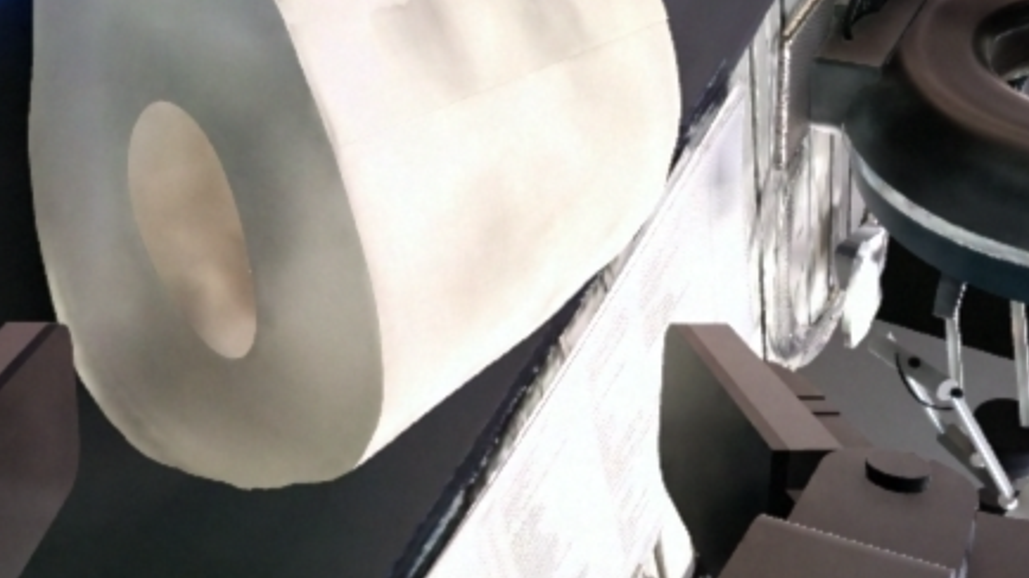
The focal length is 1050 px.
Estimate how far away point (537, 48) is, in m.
0.20
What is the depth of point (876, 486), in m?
0.09
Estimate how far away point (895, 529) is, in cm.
8.0
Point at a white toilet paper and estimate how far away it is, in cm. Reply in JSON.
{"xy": [404, 50], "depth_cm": 17.0}
